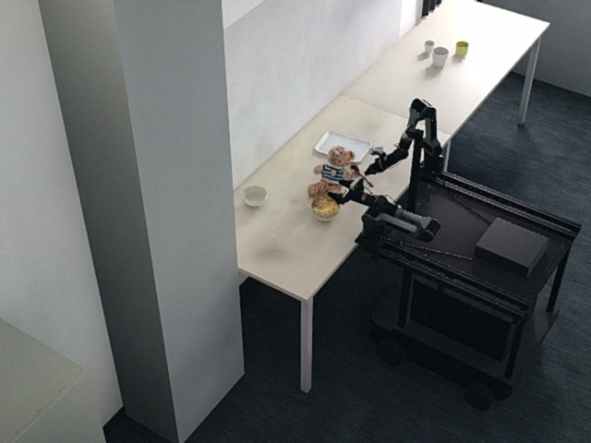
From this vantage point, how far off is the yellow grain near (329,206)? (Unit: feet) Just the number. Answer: 14.4
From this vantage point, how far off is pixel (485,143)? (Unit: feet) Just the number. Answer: 19.8
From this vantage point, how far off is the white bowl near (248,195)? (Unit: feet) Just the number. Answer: 14.7
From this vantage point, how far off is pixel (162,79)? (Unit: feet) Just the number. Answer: 10.2
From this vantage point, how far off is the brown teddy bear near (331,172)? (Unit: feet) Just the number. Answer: 14.7
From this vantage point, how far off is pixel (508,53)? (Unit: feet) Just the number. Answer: 17.9
